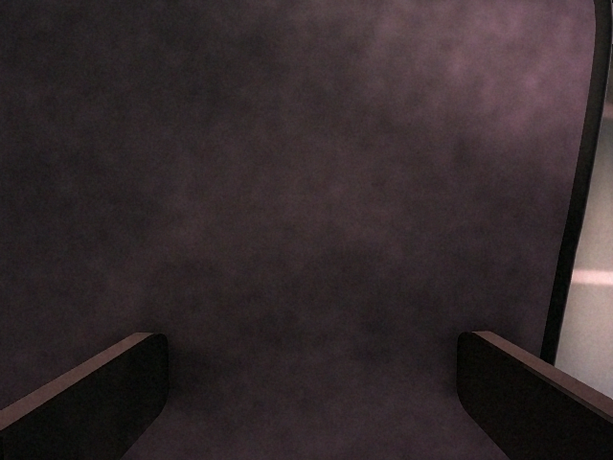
Query: What's the as-the-crow-flies distance from the surface at (276, 453) to the surface at (296, 272)? No need to be exact.
Result: 5 centimeters.
Query: Give an estimate of the distance between the surface at (288, 321) and the surface at (212, 156). No need to be exact.
Result: 5 centimeters.
Query: Can you estimate how far the surface at (485, 386) is from the surface at (293, 293)? No need to be exact.
Result: 5 centimeters.
Query: What's the distance from my viewpoint to the surface at (485, 386)? No need to be exact.
Result: 7 centimeters.
